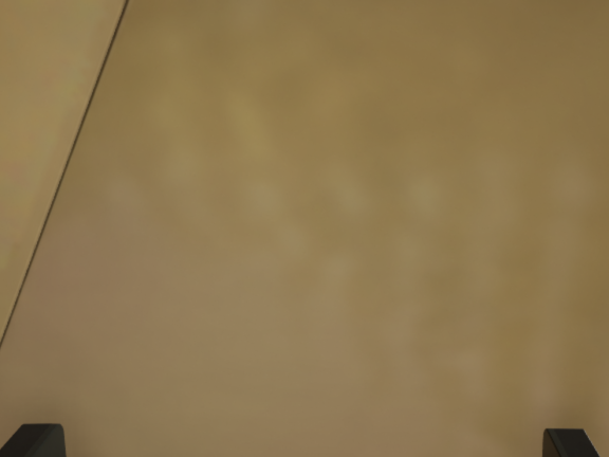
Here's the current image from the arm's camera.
(1) From the camera's point of view, is point (200, 304) or point (513, 57) farther away?
a) point (200, 304)
b) point (513, 57)
Solution: a) point (200, 304)
(2) Which one is deeper in the image, point (368, 409) or point (312, 88)?
a) point (368, 409)
b) point (312, 88)
Solution: a) point (368, 409)
(3) Guess how far point (463, 189) is from the lens.
a) 50.9 cm
b) 13.3 cm
c) 6.8 cm
d) 26.1 cm
Solution: b) 13.3 cm
(4) How much further away from here is point (596, 309) than point (605, 123)?
a) 4.1 cm
b) 8.5 cm
c) 1.0 cm
d) 2.0 cm
Solution: d) 2.0 cm
